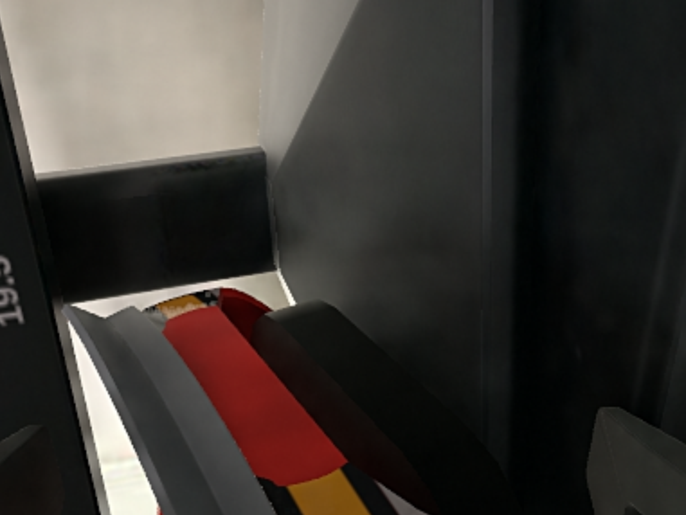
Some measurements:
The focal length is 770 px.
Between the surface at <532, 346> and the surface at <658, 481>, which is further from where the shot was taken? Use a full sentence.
Between the surface at <658, 481> and the surface at <532, 346>, the one lying at greater depth is the surface at <532, 346>.

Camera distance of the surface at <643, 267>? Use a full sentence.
Along the camera's viewing axis, the surface at <643, 267> is 106 mm out.

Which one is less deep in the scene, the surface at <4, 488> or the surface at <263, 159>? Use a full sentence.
Between the surface at <4, 488> and the surface at <263, 159>, the one that comes first in depth is the surface at <4, 488>.

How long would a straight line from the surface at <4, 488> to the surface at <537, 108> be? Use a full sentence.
The segment joining the surface at <4, 488> and the surface at <537, 108> has a length of 98 mm.

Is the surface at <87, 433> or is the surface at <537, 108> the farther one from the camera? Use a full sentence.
Of the two, the surface at <87, 433> and the surface at <537, 108>, the farther is the surface at <87, 433>.

